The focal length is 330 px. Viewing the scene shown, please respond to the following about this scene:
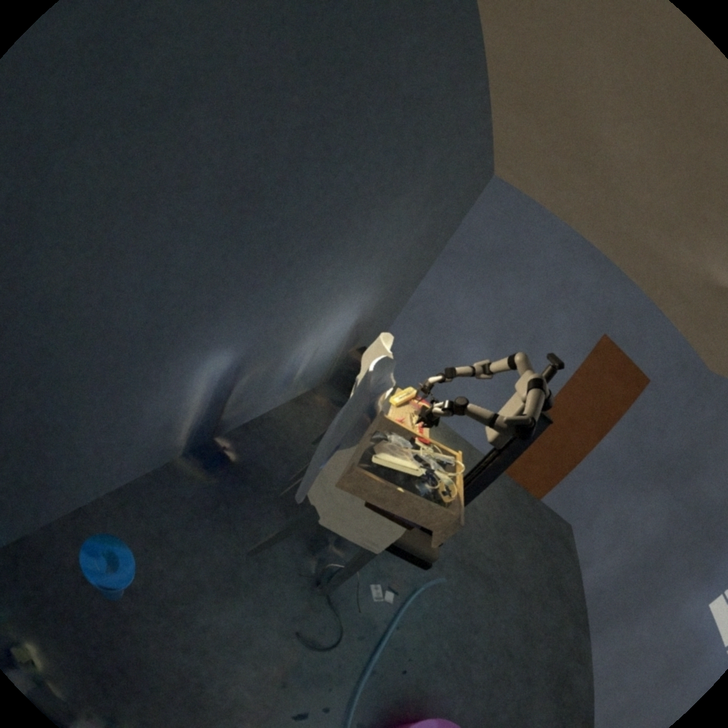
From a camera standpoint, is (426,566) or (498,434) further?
(426,566)

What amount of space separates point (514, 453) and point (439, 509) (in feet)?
2.44

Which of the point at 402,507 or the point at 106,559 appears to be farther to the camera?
the point at 402,507

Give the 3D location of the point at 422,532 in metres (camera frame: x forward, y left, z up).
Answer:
(1.830, -0.365, -1.051)

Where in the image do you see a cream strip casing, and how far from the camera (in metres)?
(405, 468), 1.099 metres

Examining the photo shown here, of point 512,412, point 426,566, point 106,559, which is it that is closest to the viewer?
point 106,559

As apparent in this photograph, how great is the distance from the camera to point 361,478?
3.442 ft

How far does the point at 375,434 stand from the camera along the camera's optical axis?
134.8cm

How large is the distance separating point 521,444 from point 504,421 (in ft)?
1.70

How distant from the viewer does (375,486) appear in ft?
3.46

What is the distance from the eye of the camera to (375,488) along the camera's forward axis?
1058 millimetres

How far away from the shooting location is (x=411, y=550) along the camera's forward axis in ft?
5.61

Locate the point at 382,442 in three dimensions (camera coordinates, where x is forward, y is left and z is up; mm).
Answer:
(1266, -74, -310)

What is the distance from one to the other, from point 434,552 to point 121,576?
1673mm

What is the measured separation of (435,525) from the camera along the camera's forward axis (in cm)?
109.4

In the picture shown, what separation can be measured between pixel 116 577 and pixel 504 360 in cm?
197.8

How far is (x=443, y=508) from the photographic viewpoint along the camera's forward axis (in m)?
1.06

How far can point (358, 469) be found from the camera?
104.1 centimetres
